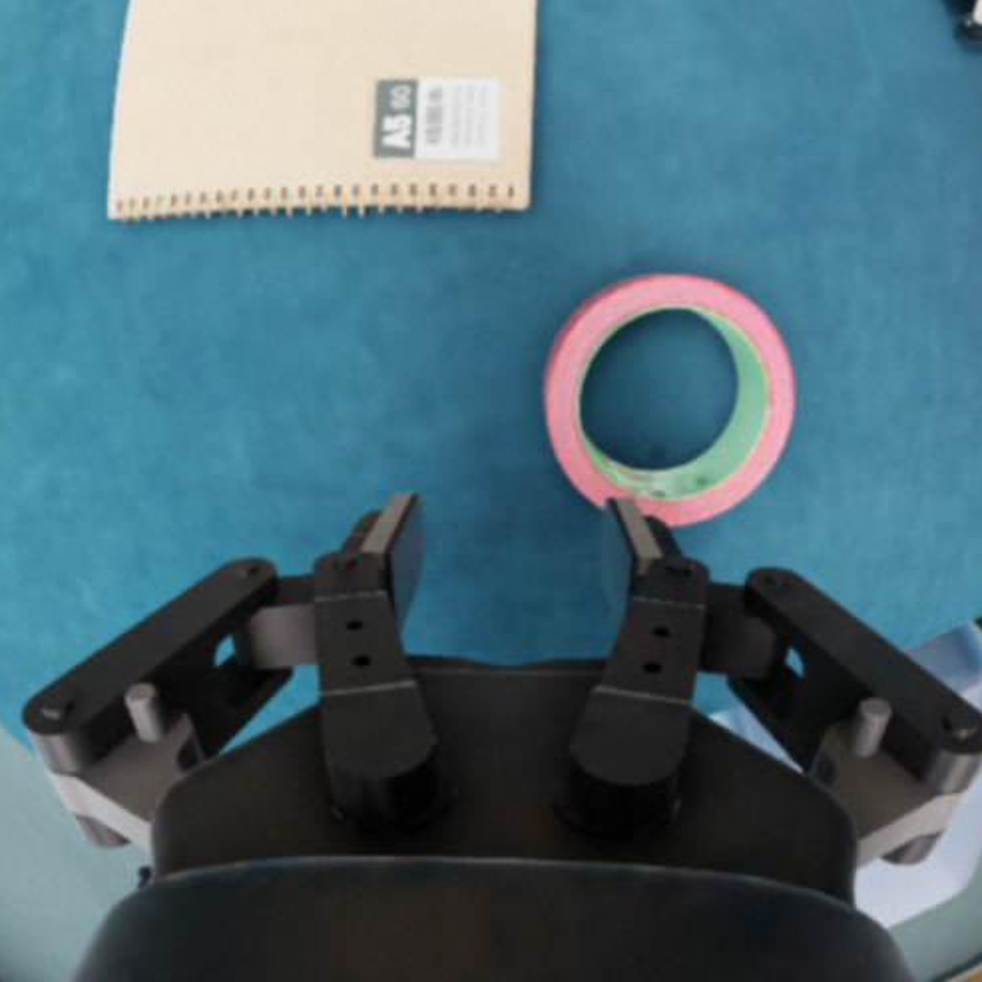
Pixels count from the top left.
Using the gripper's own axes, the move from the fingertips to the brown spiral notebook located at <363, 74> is 0.07 m left, 0.16 m up and 0.13 m forward.
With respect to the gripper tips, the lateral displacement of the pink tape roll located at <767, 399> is 0.10 m right.
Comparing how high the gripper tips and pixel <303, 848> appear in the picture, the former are higher.
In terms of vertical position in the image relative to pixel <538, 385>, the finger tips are further down.
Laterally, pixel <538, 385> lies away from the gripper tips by 0.01 m right.
